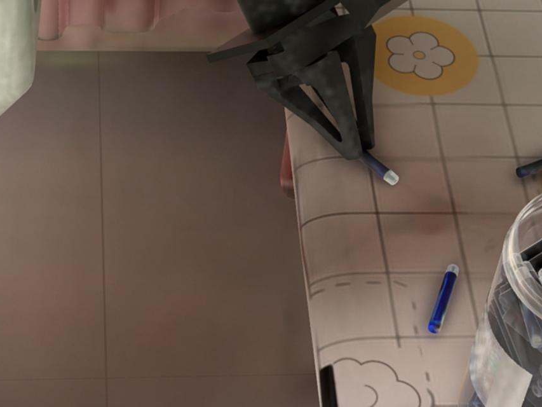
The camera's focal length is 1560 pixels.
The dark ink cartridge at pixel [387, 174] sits 987 millimeters from the camera.
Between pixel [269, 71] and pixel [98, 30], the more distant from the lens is pixel [98, 30].
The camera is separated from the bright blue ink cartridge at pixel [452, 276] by 934 millimeters.
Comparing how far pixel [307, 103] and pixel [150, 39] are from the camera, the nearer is pixel [307, 103].
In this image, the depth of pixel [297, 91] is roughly 993 millimeters.
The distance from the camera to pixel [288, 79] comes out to 980 millimeters.
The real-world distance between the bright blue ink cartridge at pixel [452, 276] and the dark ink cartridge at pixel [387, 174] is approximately 88 millimeters.
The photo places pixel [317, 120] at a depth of 990 millimeters.
